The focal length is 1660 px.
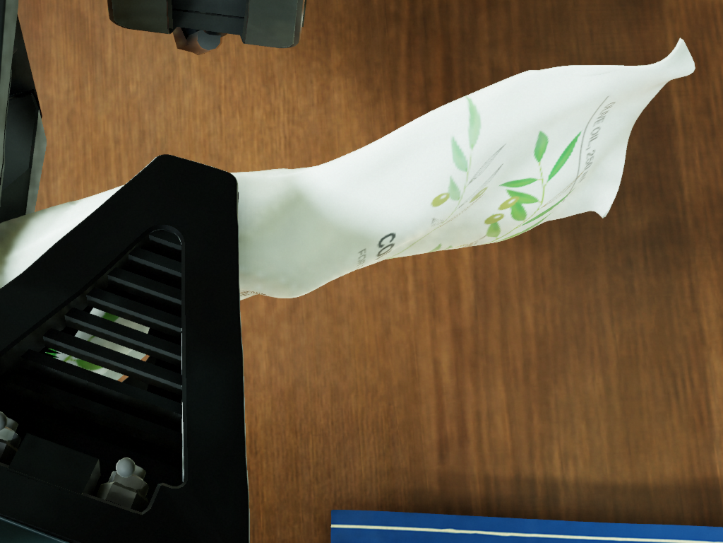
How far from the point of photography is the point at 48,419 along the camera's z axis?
0.27m

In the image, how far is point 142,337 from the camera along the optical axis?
0.897ft

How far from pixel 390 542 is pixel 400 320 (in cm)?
8.4

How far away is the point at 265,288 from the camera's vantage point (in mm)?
314

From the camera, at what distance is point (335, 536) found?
0.54 meters

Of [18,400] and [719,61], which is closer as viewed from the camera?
[18,400]

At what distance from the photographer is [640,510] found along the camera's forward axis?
570 mm

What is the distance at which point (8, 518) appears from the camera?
243 millimetres

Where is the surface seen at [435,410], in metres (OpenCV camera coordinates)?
(0.026, 0.048, 0.574)

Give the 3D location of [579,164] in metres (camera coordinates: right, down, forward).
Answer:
(0.047, -0.023, 0.356)

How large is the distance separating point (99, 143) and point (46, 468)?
0.36 m

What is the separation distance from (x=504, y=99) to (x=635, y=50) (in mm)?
323

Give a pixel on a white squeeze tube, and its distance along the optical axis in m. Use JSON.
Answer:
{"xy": [572, 165], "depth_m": 0.355}

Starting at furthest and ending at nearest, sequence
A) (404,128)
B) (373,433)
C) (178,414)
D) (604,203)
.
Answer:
1. (373,433)
2. (604,203)
3. (404,128)
4. (178,414)

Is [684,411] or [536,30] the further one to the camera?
[536,30]

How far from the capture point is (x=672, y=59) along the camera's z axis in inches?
12.64

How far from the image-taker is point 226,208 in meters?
0.28

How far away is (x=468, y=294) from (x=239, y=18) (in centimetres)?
24.4
